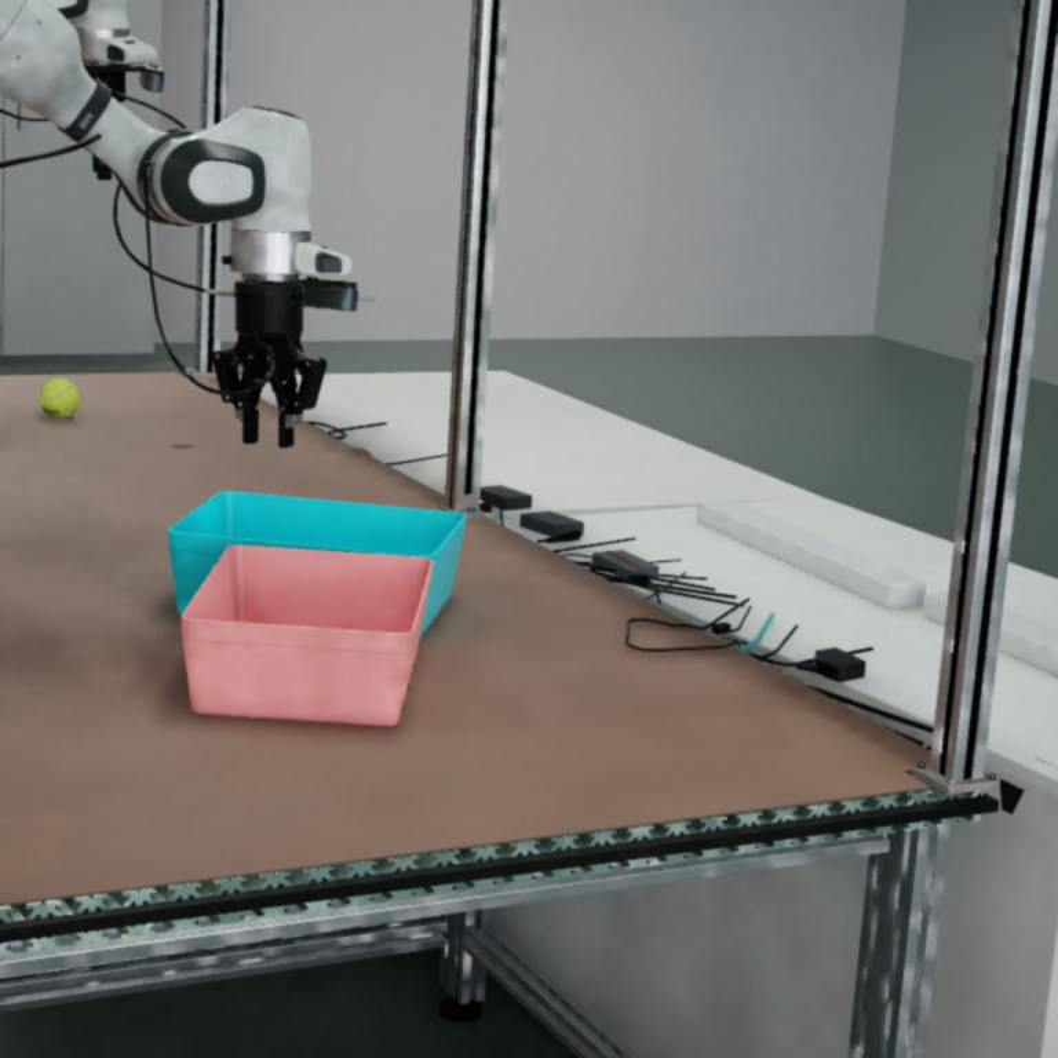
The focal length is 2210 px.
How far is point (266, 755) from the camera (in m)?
2.179
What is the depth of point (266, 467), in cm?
348.4
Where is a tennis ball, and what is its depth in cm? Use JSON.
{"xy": [57, 397], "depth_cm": 372.8}
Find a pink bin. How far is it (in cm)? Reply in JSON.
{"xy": [248, 663], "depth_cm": 226.5}
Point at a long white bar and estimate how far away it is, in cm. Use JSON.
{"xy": [836, 558], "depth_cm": 301.8}
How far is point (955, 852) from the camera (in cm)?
243.4
